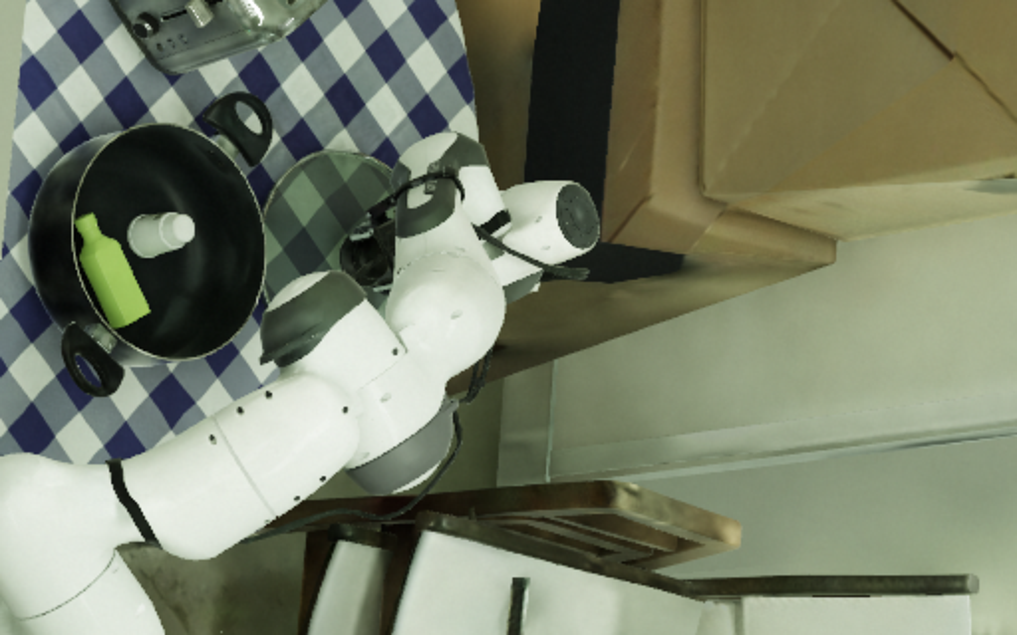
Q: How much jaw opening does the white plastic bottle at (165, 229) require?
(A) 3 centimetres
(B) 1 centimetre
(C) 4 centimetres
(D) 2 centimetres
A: (C) 4 centimetres
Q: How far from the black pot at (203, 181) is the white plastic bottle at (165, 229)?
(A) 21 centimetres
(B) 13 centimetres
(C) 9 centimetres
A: (C) 9 centimetres
